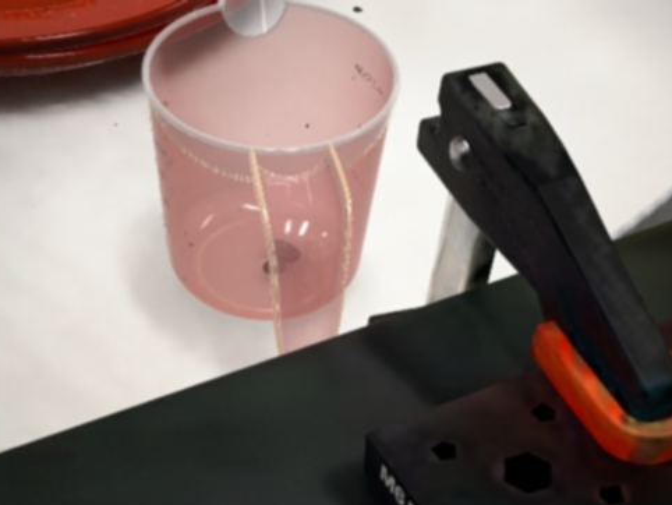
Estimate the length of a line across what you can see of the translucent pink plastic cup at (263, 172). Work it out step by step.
Real span: about 7.3 cm
Opposite edges: (154, 147), (373, 197)
Span in the image = sqrt((373 - 154)^2 + (197 - 147)^2) = 225 px
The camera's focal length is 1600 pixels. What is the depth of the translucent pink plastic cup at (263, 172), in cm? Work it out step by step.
Depth = focal length * real span / span in the image = 1600 * 7.3 / 225 = 51.9 cm
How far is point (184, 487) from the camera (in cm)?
34.2
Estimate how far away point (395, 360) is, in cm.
37.3
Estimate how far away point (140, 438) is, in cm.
35.1
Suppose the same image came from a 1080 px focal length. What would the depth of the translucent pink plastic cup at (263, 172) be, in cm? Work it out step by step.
Depth = focal length * real span / span in the image = 1080 * 7.3 / 225 = 35.0 cm
